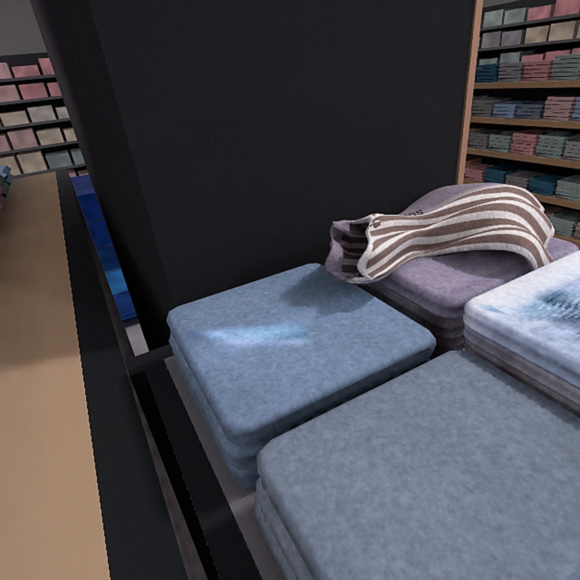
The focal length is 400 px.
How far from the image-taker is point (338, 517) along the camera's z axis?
0.193 meters

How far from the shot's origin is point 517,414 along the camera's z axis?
0.773 ft

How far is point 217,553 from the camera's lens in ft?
0.789

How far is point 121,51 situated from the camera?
0.322m

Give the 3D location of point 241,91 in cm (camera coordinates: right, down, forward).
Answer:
(-4.6, -18.9, 37.9)

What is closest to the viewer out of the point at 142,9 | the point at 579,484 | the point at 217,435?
the point at 579,484

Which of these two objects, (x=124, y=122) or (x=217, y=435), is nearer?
(x=217, y=435)

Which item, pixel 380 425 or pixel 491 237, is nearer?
pixel 380 425

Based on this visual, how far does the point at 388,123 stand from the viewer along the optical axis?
0.472 m

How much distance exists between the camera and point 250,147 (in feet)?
1.325

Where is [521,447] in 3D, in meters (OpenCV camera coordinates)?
(0.126, 0.086, 0.216)

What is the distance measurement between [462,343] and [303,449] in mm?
180

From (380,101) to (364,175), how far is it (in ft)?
0.269

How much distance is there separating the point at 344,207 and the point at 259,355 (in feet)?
0.841

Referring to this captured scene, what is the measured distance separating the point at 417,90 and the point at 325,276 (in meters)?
0.261

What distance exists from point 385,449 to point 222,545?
0.119 meters

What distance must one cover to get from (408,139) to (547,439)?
387 mm

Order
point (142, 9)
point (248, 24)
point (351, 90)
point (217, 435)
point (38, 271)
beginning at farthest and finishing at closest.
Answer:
point (38, 271)
point (351, 90)
point (248, 24)
point (142, 9)
point (217, 435)

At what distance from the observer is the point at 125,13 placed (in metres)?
0.314

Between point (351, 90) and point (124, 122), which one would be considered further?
point (351, 90)

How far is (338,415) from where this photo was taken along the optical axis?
0.814ft

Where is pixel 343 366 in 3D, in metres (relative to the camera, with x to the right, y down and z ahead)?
(0.039, 0.055, 0.284)

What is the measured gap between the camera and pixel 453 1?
449 mm
